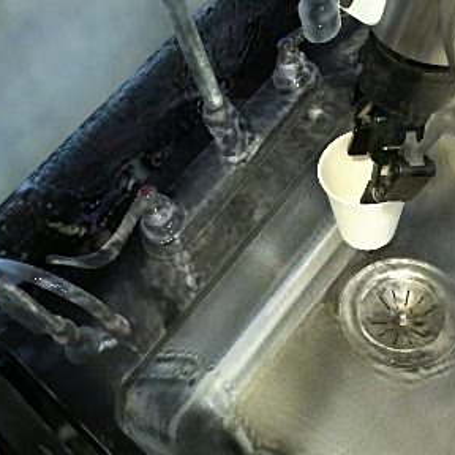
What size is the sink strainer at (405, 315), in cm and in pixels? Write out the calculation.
True size ≈ 8.4 cm
Edges: (360, 315), (445, 315)
Size in pixels = 445 - 360 = 85 px
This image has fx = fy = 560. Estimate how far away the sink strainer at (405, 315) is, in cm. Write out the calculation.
Distance from the camera = focal length · true size / size in pixels = 560 · 8.4 / 85 = 55.3 cm
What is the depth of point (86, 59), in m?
0.483
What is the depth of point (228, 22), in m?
0.565
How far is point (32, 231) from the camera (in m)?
0.497
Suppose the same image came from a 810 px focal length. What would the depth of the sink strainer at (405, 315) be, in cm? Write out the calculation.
Distance from the camera = focal length · true size / size in pixels = 810 · 8.4 / 85 = 80.0 cm
